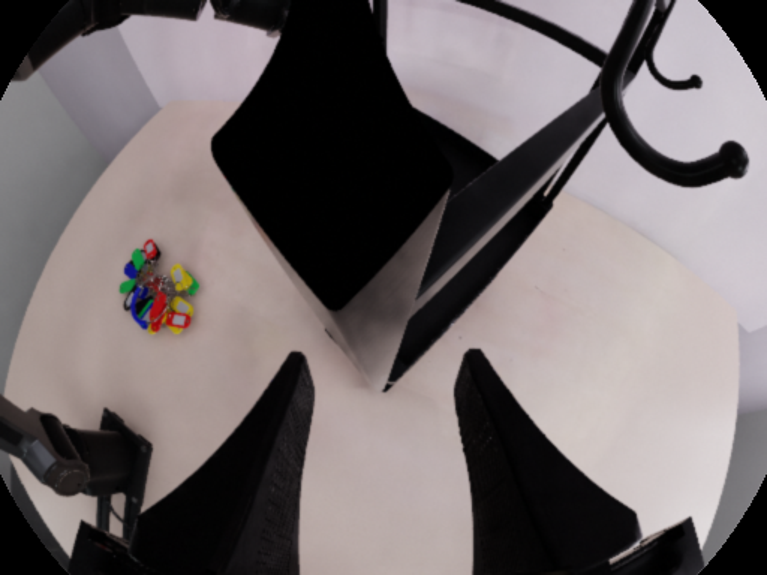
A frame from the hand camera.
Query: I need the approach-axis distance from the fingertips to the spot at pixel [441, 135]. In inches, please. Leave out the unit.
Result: 9.9
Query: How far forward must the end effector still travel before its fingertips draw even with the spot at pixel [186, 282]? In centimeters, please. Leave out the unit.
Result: 24.4
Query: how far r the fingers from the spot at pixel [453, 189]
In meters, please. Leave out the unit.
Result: 0.204
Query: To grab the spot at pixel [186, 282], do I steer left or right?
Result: left
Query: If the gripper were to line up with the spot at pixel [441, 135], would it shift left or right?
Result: right
